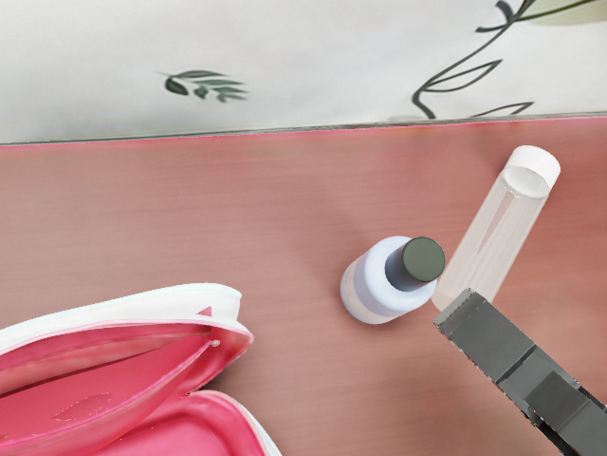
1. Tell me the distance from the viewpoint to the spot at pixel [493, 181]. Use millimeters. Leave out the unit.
566
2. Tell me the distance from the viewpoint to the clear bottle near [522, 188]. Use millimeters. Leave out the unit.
528
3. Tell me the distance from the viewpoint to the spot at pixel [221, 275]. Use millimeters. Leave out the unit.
501
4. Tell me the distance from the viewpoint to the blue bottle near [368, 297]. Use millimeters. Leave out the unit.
470
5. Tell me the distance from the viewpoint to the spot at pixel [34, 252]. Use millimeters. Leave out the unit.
478
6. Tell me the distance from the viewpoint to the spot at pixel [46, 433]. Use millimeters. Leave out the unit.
353
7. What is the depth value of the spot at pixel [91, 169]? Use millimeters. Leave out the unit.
500
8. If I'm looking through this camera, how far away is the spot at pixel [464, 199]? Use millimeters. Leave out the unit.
557
